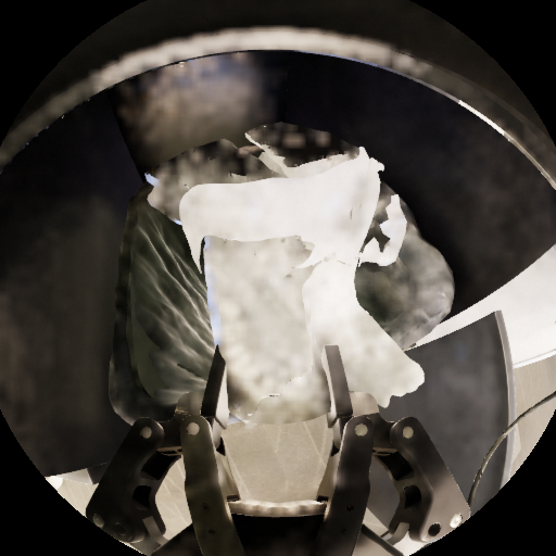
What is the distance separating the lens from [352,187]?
72mm

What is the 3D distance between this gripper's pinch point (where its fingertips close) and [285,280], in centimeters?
3.9

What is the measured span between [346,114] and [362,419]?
399 millimetres

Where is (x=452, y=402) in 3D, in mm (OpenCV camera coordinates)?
(246, 175, 189)

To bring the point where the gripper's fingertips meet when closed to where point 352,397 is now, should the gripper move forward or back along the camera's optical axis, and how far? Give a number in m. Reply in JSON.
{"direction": "back", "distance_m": 0.030}

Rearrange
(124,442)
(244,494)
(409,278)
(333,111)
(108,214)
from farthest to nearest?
(244,494), (333,111), (108,214), (409,278), (124,442)

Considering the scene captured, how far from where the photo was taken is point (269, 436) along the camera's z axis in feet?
2.051

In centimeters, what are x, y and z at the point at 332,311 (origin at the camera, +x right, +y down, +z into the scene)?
(3.1, 1.9, 11.7)

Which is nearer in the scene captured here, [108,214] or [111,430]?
[111,430]

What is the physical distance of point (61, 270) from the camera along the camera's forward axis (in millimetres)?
130

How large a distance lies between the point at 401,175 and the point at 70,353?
0.429 m

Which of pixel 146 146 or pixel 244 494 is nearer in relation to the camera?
pixel 146 146

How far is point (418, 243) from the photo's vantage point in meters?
0.213

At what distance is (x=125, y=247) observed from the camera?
0.229 m

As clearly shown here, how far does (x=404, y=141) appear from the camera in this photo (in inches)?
7.91

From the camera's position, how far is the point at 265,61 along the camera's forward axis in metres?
0.300

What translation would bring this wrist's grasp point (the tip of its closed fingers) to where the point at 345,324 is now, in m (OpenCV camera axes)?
(0.041, -0.012, 0.015)

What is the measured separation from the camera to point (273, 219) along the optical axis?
6.5cm

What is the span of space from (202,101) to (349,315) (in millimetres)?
527

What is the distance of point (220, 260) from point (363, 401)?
0.320 feet

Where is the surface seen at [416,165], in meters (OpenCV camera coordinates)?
(0.176, -0.143, 0.202)

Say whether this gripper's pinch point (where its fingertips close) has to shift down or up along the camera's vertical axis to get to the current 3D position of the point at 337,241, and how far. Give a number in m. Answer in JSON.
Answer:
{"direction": "up", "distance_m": 0.055}

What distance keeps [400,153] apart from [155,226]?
39.9cm

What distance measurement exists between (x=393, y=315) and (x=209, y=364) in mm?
336

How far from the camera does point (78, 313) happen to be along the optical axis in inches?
5.72

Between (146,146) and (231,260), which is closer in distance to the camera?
(231,260)

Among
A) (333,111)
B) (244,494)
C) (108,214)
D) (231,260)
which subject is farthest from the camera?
(244,494)
